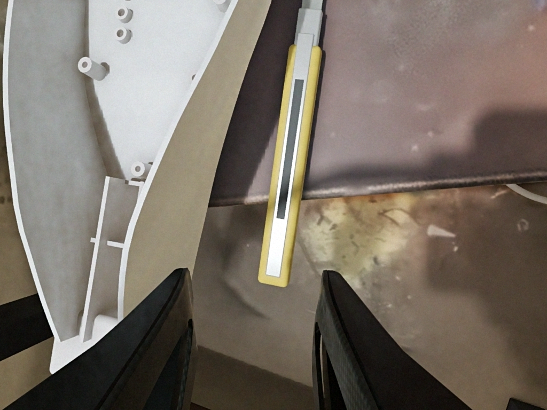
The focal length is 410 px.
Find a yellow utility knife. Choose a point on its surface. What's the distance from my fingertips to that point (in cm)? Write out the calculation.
Where the fingertips would meet: pixel (253, 291), depth ≈ 10.0 cm
Yellow utility knife: pixel (294, 117), depth ≈ 16.1 cm
Ahead = object depth − fingertip depth = 16.1 − 10.0 = 6.1 cm
Right of the fingertips ≈ 1.3 cm
Down from the fingertips ≈ -5.6 cm
Total distance = √(ahead² + right² + down²) = √(6.1² + 1.3² + (-5.6)²) = 8.4 cm
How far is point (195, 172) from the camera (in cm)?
14.2
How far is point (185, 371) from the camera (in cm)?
8.9
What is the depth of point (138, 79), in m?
0.161
